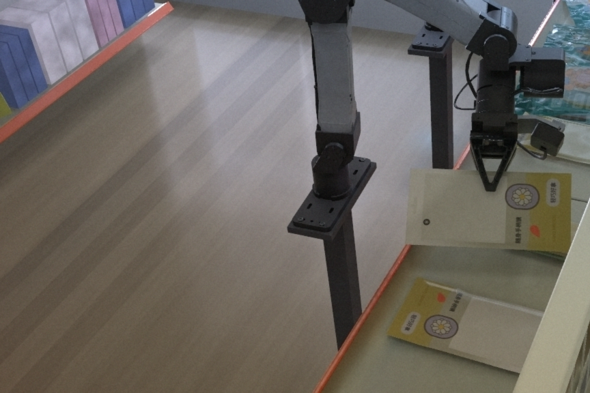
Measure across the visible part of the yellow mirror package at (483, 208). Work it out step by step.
True size ≈ 22.9 cm
Edge pixels: (407, 205), (570, 212)
Size in pixels = √((570 − 407)² + (212 − 205)²) = 163 px
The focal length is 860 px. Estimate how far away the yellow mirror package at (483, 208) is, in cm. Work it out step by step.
Depth = focal length × true size ÷ size in pixels = 860 × 22.9 ÷ 163 = 120.8 cm
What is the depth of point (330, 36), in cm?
126.9
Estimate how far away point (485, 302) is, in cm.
123.9
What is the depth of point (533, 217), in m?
1.212
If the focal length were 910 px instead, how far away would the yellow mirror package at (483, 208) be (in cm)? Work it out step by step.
Depth = focal length × true size ÷ size in pixels = 910 × 22.9 ÷ 163 = 127.8 cm
